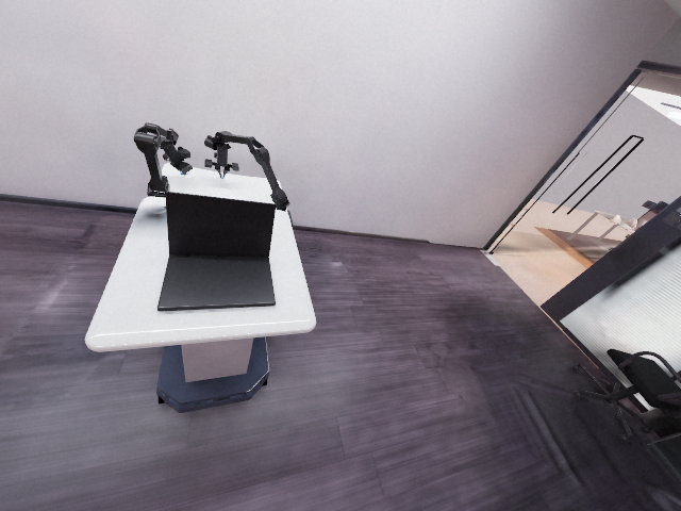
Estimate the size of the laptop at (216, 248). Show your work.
Physical span ≈ 40.9 cm
Endpoints: (216, 308), (217, 197)
Apparent span = √((217 − 216)² + (308 − 197)²) = 111 px
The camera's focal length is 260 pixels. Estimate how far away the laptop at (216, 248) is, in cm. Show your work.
Depth = focal length × physical span / apparent span = 260 × 40.9 / 111 = 95.8 cm
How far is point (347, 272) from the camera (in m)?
2.43
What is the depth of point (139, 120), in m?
1.73
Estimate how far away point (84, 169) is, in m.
1.84
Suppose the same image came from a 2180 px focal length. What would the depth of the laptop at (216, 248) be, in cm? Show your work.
Depth = focal length × physical span / apparent span = 2180 × 40.9 / 111 = 803.3 cm
